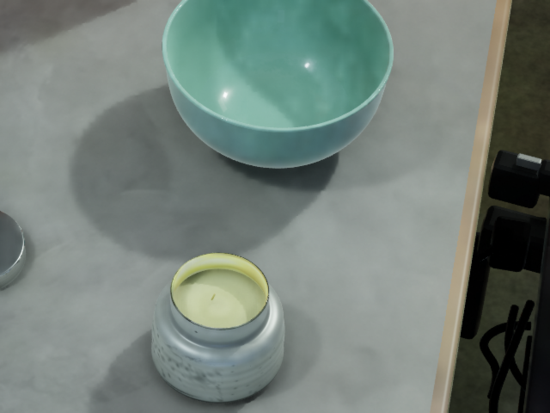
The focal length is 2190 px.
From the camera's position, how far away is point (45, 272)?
1.38m

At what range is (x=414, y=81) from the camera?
1.50m

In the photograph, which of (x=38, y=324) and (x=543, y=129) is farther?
(x=543, y=129)

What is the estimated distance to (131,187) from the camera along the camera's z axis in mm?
1428

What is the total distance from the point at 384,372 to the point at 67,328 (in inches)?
7.76

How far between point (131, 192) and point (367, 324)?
184mm

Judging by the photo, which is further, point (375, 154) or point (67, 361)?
point (375, 154)

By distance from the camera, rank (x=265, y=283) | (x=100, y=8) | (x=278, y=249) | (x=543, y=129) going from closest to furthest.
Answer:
1. (x=265, y=283)
2. (x=278, y=249)
3. (x=100, y=8)
4. (x=543, y=129)

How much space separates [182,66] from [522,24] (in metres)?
1.25

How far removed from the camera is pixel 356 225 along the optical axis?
141.4 cm

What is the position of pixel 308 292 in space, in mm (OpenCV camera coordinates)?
(21, 54, 1376)

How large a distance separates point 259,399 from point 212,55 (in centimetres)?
27.1

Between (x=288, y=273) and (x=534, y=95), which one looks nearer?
(x=288, y=273)

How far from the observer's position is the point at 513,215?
149.2 centimetres

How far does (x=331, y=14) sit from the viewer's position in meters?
1.47

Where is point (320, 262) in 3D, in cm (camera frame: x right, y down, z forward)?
(2.9, 3.6, 139.2)

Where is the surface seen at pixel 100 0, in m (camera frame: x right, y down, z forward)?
(-0.123, -0.145, 1.543)

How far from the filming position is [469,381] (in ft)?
7.48

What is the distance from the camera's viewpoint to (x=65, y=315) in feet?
4.45

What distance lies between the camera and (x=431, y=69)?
151.2cm

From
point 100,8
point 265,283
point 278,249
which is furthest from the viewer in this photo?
point 100,8

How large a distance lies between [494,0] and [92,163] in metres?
0.33

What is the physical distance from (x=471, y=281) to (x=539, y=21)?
1.16 metres
